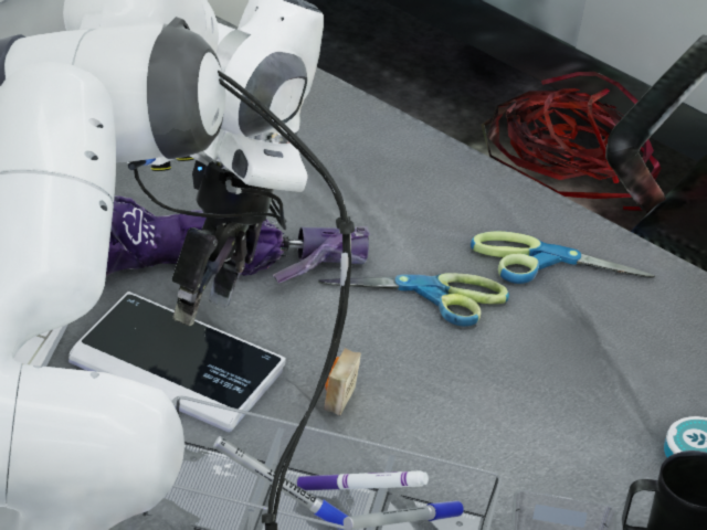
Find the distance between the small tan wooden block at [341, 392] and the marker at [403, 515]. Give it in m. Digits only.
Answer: 0.20
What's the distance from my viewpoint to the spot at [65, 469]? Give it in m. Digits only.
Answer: 1.96
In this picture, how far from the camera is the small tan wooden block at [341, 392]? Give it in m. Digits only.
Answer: 2.69
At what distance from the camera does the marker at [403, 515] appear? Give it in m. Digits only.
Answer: 2.53
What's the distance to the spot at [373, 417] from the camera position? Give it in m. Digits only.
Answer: 2.71
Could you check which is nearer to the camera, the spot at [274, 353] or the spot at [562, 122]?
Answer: spot at [274, 353]
